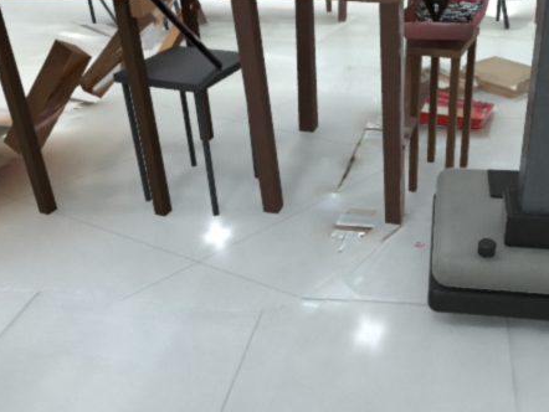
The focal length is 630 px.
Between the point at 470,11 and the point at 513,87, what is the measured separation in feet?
3.15

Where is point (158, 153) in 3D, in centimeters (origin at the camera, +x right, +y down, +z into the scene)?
(-34.4, -15.8, 190.2)

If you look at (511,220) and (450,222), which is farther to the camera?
(450,222)

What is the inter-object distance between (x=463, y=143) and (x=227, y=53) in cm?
83.4

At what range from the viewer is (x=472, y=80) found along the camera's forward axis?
76.45 inches

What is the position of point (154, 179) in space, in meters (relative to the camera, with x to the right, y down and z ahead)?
(-0.360, -0.082, 1.930)

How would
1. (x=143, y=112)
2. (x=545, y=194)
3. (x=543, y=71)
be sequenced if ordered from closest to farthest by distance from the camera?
1. (x=543, y=71)
2. (x=545, y=194)
3. (x=143, y=112)

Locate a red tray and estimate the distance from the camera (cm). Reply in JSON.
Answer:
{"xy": [416, 30], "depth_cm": 167.6}

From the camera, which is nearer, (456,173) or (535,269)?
(535,269)

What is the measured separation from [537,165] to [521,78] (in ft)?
5.05

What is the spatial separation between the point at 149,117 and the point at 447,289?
0.97 meters

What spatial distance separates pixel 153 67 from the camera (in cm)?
189.5

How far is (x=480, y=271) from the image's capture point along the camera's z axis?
1.36 meters

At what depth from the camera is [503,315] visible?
4.562ft

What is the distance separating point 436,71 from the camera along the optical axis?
6.511ft

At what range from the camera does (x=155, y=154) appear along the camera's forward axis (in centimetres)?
189.3

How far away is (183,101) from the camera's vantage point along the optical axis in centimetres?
215.1

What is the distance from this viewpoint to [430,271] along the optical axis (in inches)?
58.74
